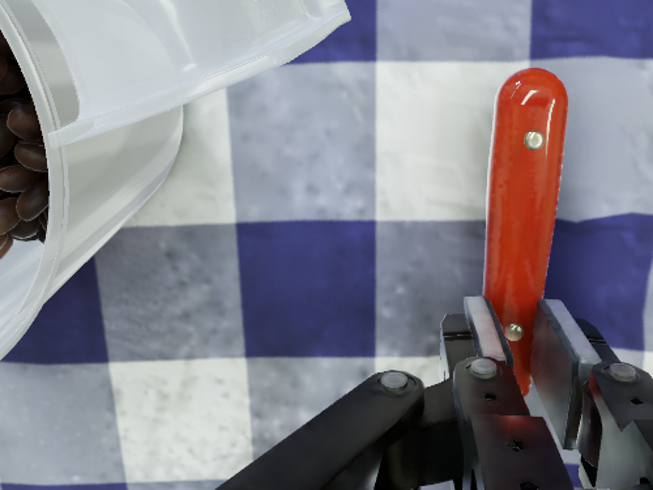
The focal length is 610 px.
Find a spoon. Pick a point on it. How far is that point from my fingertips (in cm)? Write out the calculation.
Where the fingertips would meet: at (508, 328), depth ≈ 16.7 cm
Spoon: at (538, 122), depth ≈ 14.4 cm
Forward = object depth - fingertip depth = 14.4 - 16.7 = -2.3 cm
Right of the fingertips ≈ 0.3 cm
Down from the fingertips ≈ -5.3 cm
Distance = √(forward² + right² + down²) = √((-2.3)² + 0.3² + (-5.3)²) = 5.8 cm
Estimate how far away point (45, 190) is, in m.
0.135
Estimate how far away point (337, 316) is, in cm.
18.3
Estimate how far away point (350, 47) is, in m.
0.163
